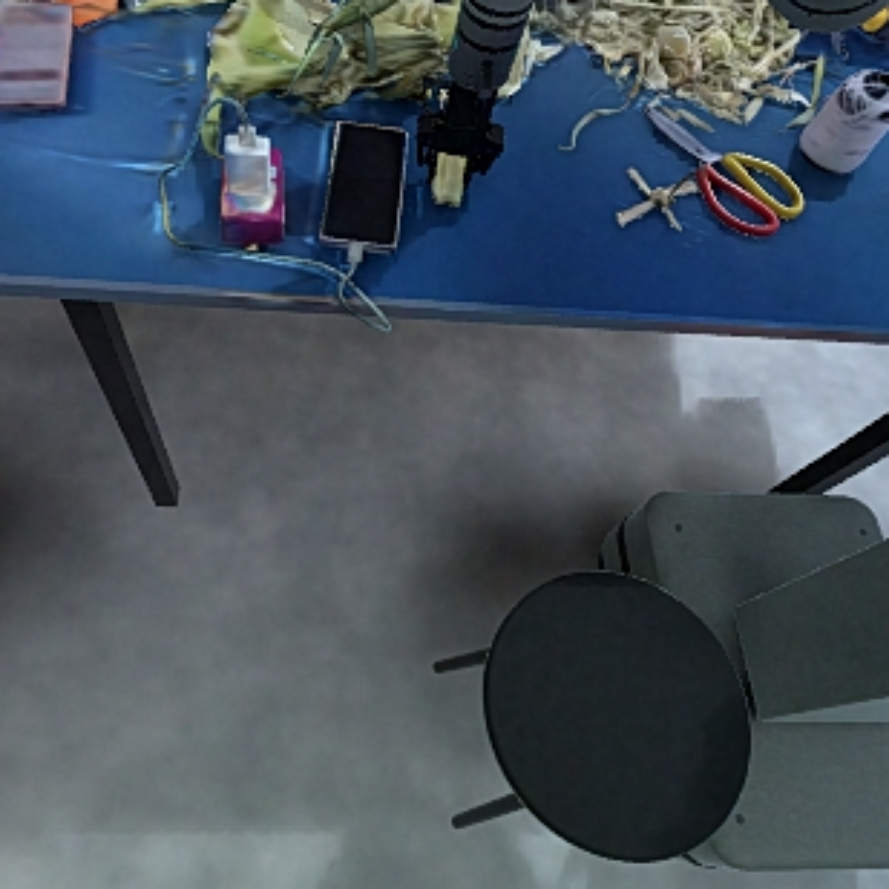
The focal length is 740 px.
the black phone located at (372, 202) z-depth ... 76.2 centimeters
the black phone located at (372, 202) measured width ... 7.8 centimeters
